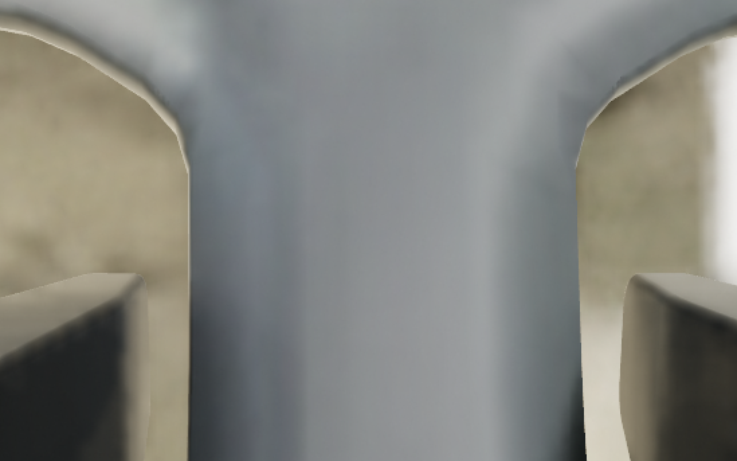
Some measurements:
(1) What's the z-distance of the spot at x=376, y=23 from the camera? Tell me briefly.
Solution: 11.4 cm from the camera.
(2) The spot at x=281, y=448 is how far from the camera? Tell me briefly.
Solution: Depth: 10.5 cm.
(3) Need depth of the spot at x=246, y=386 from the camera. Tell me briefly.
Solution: Roughly 10.6 cm.
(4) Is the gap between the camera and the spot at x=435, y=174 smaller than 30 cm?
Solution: yep
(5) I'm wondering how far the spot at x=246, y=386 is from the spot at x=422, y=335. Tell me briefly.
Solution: Approximately 1.2 cm.
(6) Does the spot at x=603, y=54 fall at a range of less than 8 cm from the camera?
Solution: nope
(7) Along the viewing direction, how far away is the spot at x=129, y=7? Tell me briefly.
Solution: Roughly 11.3 cm.
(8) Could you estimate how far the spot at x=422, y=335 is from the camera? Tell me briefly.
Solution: Close to 10.7 cm.
